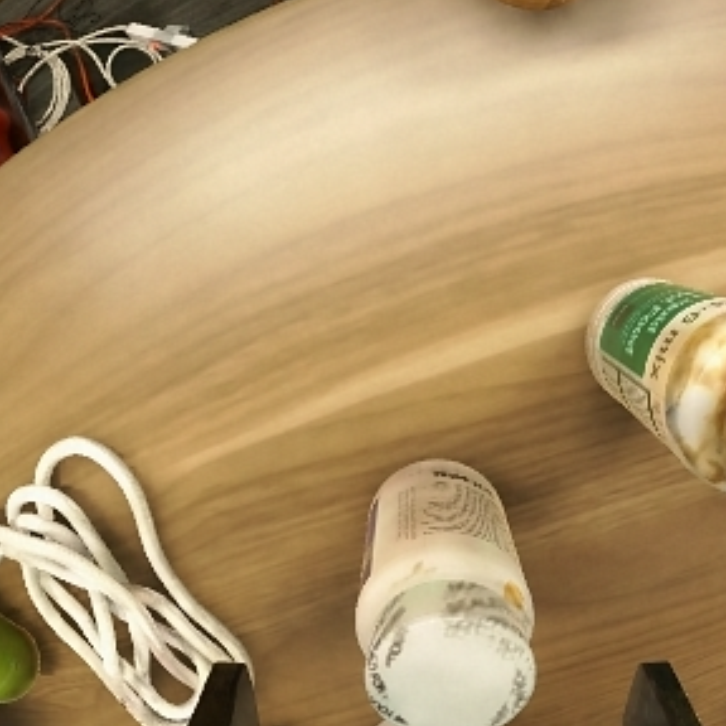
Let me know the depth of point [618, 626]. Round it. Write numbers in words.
twenty centimetres

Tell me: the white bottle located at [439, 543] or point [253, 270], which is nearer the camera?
the white bottle located at [439, 543]

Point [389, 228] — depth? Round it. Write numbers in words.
eighteen centimetres

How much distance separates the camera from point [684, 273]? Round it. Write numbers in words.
eighteen centimetres

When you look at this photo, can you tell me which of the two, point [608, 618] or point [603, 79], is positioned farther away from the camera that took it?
point [608, 618]

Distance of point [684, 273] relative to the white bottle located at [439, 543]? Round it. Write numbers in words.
twelve centimetres

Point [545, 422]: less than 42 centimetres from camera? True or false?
true

